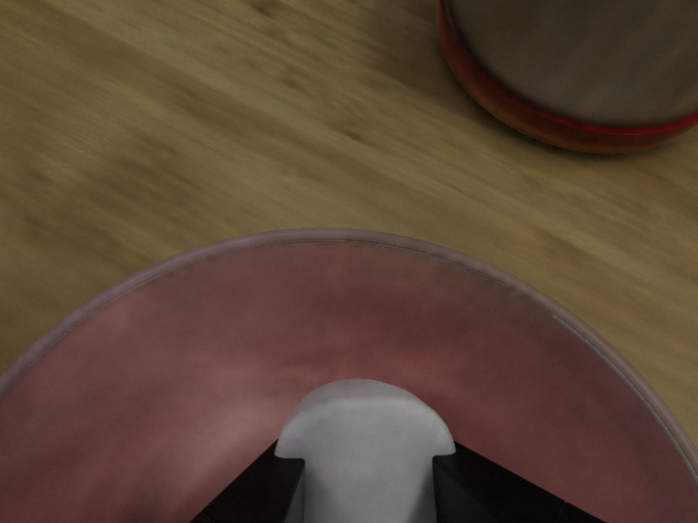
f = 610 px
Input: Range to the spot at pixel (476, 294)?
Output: 11.3 cm
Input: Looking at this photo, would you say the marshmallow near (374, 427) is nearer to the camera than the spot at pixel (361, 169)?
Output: Yes
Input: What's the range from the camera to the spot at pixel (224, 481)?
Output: 16.4 cm
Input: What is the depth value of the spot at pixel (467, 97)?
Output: 23.3 cm
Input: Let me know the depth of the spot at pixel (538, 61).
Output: 19.7 cm
